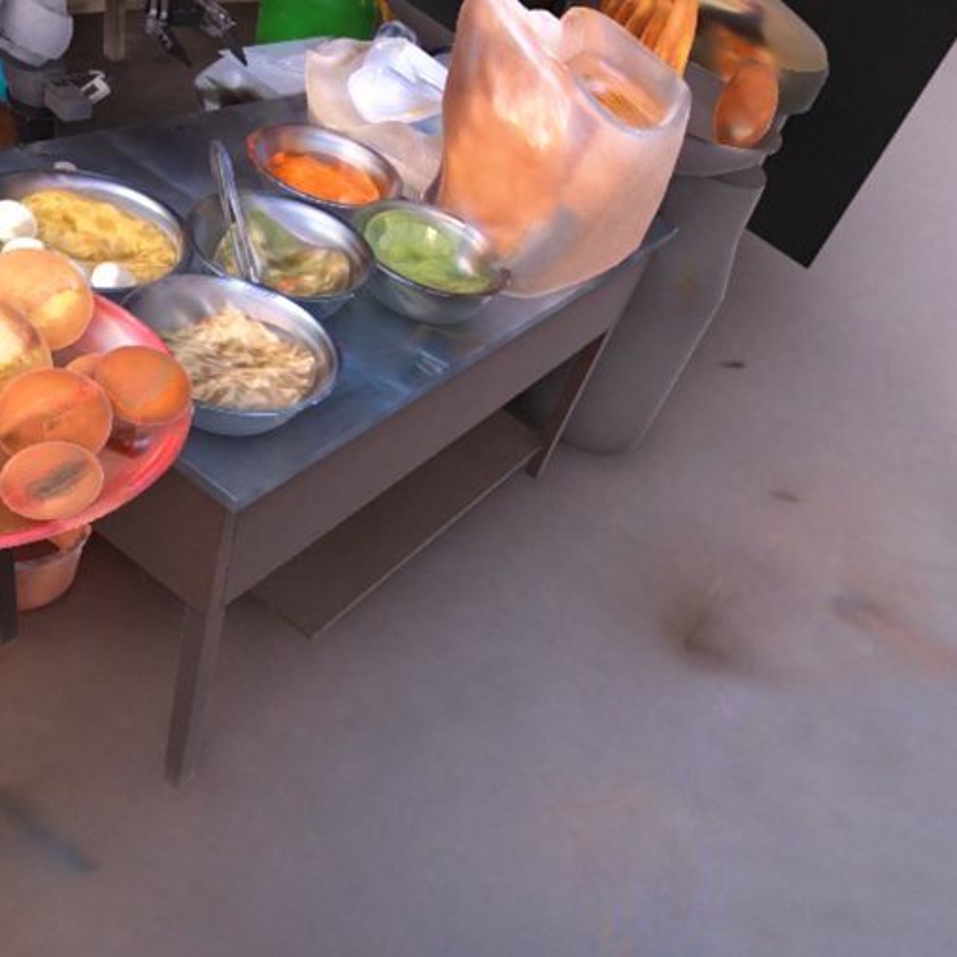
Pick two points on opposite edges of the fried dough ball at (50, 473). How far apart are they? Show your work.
Real size ≈ 6.2 cm
Edge pixels: (50, 441), (50, 519)
Apparent size = 519 − 441 = 78 px
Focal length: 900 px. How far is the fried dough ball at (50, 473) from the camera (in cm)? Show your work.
Depth = focal length × real size / apparent size = 900 × 6.2 / 78 = 71.5 cm
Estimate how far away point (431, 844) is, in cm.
152.8
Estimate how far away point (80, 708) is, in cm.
145.3
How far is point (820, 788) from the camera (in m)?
1.953
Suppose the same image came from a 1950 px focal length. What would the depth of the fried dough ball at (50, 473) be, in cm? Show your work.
Depth = focal length × real size / apparent size = 1950 × 6.2 / 78 = 155.0 cm
